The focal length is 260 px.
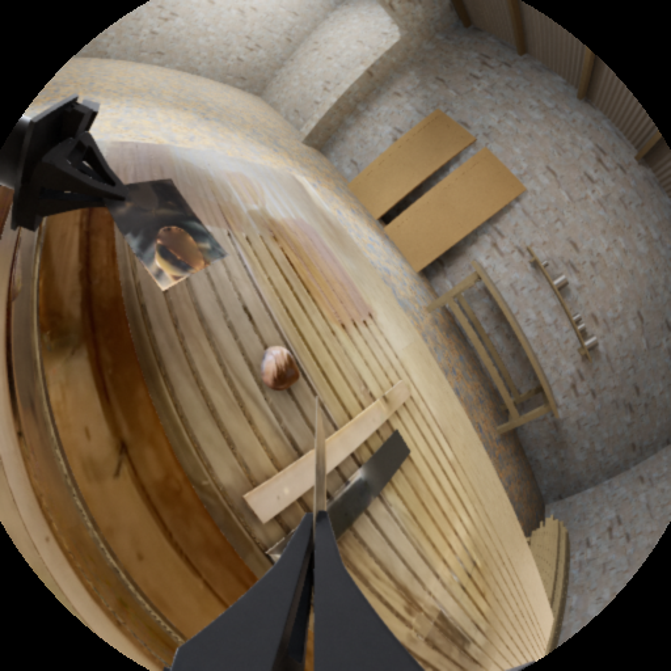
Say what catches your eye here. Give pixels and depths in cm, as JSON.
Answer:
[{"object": "long plank", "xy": [197, 587], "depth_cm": 10.3}, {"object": "thin light wooden strip", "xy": [287, 492], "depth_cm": 21.1}]

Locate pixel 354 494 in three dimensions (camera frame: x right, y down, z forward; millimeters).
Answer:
(21, 176, 255)

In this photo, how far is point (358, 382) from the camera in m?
0.36

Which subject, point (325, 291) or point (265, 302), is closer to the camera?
point (265, 302)

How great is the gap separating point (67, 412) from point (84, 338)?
0.06 metres

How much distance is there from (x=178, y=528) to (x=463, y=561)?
43.8cm

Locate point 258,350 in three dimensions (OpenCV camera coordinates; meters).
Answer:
(-0.085, 0.017, 0.286)

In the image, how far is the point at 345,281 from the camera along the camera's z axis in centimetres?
48.9

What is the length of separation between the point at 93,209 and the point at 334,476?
41.8cm

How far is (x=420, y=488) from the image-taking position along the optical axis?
327 millimetres

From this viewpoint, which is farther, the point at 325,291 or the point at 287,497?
the point at 325,291

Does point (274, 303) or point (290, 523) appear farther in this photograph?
point (274, 303)

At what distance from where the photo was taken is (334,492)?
248mm

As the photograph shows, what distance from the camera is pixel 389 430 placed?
35.3 cm

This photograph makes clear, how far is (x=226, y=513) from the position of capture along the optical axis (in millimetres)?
172

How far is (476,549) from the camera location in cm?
32.3

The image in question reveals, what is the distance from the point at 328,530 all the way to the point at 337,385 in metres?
0.26

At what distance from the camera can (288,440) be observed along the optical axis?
250 millimetres
